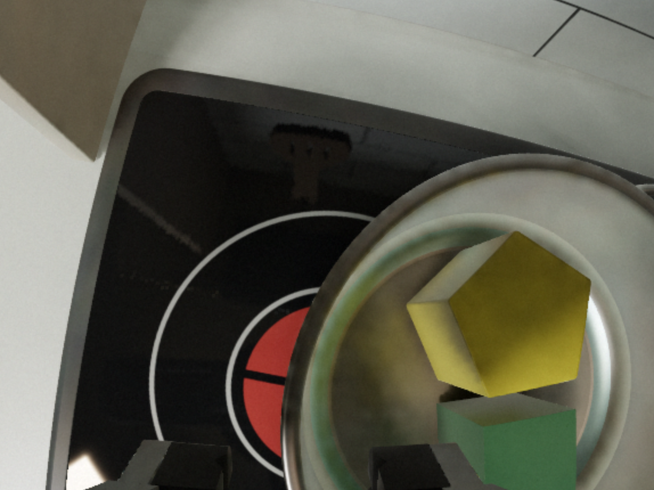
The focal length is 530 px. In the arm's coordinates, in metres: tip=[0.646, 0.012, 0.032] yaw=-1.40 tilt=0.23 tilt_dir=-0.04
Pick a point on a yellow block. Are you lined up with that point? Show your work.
Yellow block: pixel (489, 299)
Going straight down, the gripper lands at: (296, 457)
Error right in the image ~ 0.045 m
Error up in the image ~ 0.033 m
Image right, in the arm's axes = (cos(yaw), sin(yaw)) = (cos(-1.40), sin(-1.40)) = (0.170, -0.985)
Image up, in the arm's axes = (-sin(yaw), cos(yaw)) = (0.985, 0.170)
Move = error right * image right + error up * image up = 0.045 * (0.170, -0.985) + 0.033 * (0.985, 0.170) = (0.040, -0.039) m
Target = tip + move = (0.646, 0.012) + (0.040, -0.039) = (0.686, -0.027) m
Length of the move = sqrt(0.040**2 + (-0.039)**2) = 0.056 m
Lined up (within 0.02 m)? 0.056 >= 0.02, so no
